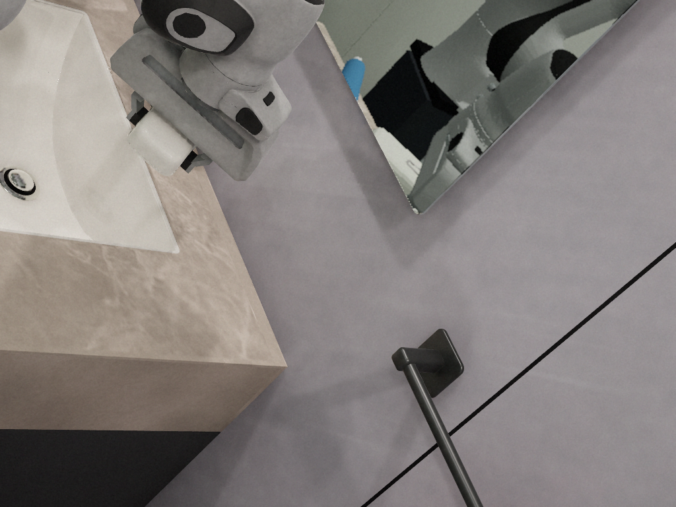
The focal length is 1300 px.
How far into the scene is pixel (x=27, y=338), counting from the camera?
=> 1.38 meters.
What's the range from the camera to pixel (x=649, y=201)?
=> 1.27 meters.
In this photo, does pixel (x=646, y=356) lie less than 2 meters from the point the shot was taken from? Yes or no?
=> Yes.
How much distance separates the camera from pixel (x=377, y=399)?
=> 1.51 meters.
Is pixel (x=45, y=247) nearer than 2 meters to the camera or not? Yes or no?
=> Yes.
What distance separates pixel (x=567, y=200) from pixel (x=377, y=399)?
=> 0.34 meters.
